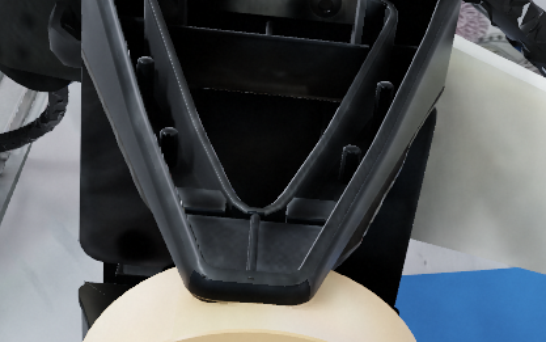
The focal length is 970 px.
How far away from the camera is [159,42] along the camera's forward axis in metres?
0.153

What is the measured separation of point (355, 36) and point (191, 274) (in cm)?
6.5

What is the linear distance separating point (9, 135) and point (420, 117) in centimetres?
49.5

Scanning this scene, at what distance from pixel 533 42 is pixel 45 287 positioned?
0.372m

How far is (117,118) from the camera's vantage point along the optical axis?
0.495ft

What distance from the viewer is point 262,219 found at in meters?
0.126

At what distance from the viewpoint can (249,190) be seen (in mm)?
204

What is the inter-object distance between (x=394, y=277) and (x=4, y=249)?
0.402 metres

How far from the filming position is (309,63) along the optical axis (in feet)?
0.544

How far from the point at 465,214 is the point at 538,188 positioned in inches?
0.75

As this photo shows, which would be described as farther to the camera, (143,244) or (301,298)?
(143,244)

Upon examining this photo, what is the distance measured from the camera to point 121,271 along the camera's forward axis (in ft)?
0.740

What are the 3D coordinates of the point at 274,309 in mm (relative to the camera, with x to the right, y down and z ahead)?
(0, 17, 116)

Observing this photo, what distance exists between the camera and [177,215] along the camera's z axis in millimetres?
124

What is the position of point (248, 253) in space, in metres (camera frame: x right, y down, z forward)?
(-0.003, 0.010, 0.120)

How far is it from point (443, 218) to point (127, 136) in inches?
3.94

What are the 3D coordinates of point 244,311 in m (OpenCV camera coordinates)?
(-0.003, 0.017, 0.116)

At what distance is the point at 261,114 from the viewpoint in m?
0.195

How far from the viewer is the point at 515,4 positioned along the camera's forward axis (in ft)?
0.762
